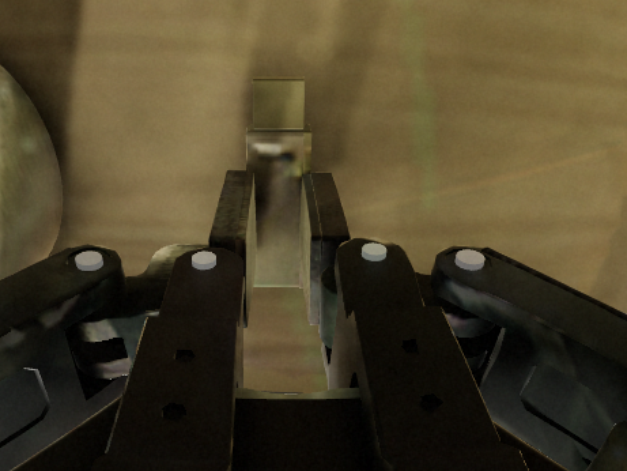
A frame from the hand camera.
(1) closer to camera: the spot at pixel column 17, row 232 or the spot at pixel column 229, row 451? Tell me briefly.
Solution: The spot at pixel column 229, row 451 is the nearer one.
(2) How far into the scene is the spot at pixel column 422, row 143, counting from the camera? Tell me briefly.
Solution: Depth: 13.7 cm.
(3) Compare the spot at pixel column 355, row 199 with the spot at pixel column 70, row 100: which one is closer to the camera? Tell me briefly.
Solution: The spot at pixel column 70, row 100 is nearer the lens.
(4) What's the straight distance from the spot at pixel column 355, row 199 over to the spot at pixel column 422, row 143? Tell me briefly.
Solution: Somewhere around 2.5 cm.
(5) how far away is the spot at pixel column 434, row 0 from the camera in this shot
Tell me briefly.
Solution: It's 11.7 cm away.
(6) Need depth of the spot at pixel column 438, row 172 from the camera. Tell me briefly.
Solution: About 14.2 cm from the camera.
